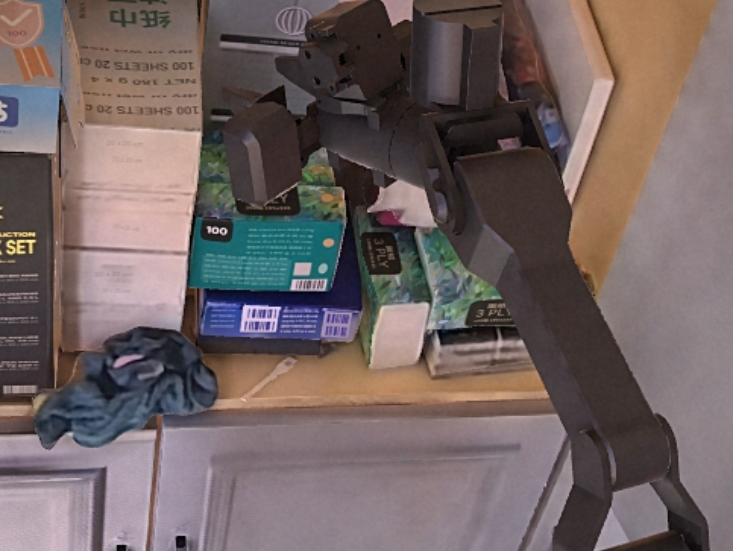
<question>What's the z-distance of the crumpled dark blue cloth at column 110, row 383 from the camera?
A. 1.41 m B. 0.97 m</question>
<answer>A.</answer>
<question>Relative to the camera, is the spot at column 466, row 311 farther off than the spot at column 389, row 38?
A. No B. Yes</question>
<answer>B.</answer>
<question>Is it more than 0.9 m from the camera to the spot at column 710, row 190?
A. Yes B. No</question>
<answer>A.</answer>
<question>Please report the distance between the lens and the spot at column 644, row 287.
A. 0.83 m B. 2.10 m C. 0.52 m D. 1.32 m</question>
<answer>D.</answer>
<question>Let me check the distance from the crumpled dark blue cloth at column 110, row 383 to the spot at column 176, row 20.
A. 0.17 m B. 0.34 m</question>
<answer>B.</answer>
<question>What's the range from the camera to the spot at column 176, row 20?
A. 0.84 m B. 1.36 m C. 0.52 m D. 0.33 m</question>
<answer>B.</answer>
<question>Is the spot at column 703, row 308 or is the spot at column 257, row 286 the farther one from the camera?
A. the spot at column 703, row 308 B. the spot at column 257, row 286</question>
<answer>B.</answer>
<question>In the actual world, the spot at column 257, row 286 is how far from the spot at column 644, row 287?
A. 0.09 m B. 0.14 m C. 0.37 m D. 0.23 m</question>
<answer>C.</answer>
